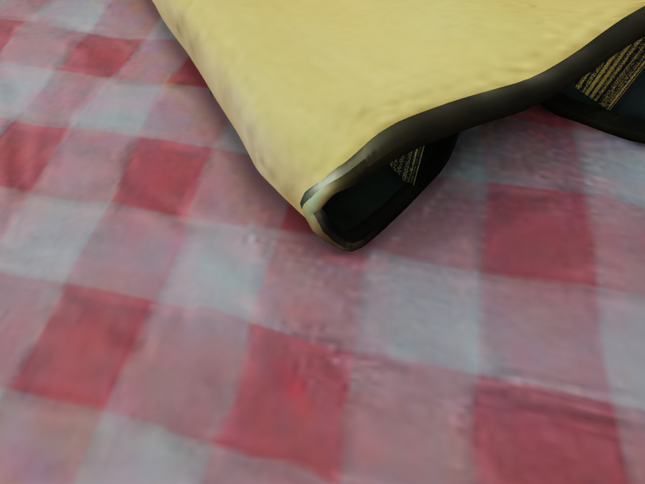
The estimated depth of point (486, 32) from the camera is 10.4 centimeters.
From the look of it, point (613, 126) is 12.8 centimeters from the camera.
The vector from point (417, 10) to point (613, 126) has a length of 7.8 centimeters.
The distance separating point (543, 7) and point (410, 69) is roughly 5.4 centimeters.
The distance between the camera and point (417, 10) comes out to 12.0 centimeters.
Looking through the camera, point (543, 7) is about 11.5 centimeters away.
